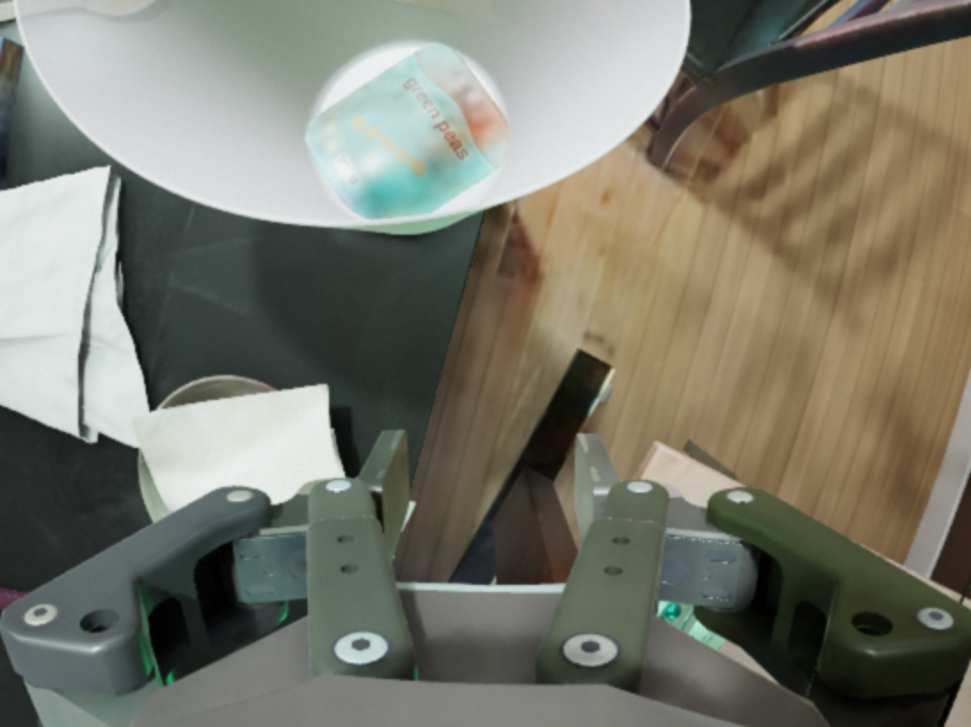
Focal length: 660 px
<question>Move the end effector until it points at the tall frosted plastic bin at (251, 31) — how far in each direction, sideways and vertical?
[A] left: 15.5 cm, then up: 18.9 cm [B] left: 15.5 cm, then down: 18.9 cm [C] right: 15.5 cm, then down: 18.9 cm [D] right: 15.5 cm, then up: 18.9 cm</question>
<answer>[A]</answer>
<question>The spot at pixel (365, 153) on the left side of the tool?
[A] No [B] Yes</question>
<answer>[B]</answer>
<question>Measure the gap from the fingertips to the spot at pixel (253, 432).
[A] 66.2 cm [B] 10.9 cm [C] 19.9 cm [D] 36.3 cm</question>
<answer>[D]</answer>
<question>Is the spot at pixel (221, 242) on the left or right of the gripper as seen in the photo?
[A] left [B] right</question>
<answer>[A]</answer>
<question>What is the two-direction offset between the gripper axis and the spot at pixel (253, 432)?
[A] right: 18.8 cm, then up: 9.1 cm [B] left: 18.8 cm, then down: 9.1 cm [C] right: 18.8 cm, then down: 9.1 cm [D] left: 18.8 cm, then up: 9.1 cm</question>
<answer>[B]</answer>
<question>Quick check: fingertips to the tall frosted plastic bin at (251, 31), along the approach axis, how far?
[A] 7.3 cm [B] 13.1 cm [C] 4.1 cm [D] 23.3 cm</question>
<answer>[D]</answer>
